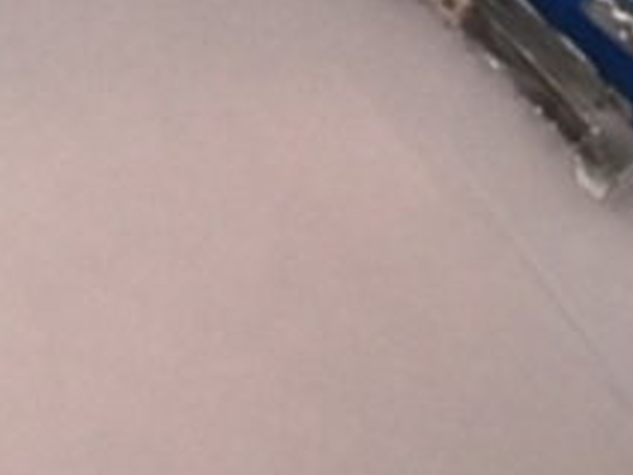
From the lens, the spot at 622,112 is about 19 inches away.
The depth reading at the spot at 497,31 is 20 inches.
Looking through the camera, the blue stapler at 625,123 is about 19 inches away.
